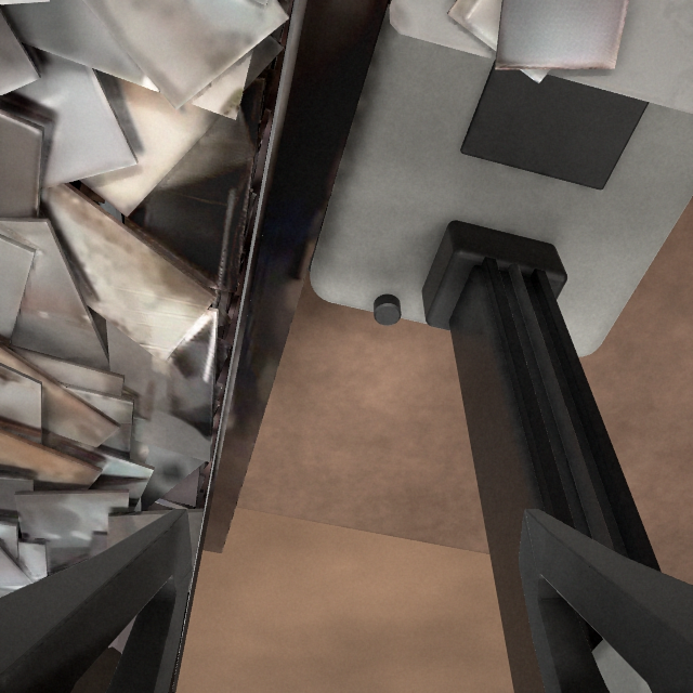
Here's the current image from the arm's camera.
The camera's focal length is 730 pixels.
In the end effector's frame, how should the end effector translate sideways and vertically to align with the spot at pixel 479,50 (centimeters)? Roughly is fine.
7 right / 9 up
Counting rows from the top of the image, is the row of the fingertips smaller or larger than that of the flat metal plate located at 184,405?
larger
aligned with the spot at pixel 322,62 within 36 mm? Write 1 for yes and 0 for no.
0
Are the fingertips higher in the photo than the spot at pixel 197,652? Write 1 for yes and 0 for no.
1
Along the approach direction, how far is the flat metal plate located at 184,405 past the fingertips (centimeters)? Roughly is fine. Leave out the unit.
26
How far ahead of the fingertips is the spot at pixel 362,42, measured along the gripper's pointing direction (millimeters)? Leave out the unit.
315
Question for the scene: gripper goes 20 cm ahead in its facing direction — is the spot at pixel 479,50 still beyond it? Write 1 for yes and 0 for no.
1
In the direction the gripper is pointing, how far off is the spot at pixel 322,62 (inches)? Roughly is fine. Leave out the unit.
13
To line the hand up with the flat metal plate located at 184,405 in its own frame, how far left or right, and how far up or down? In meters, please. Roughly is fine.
0.10 left / 0.10 down
